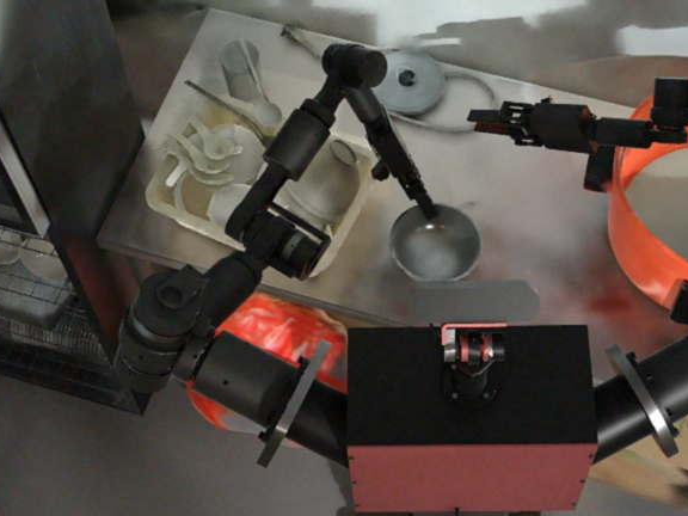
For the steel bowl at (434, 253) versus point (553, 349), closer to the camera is point (553, 349).
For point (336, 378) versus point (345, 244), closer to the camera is point (345, 244).
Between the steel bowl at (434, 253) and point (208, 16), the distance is 0.8 m.
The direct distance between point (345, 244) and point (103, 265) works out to 0.5 m.
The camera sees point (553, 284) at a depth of 2.3 m.
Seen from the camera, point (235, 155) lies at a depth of 2.4 m.
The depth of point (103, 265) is 2.5 m.
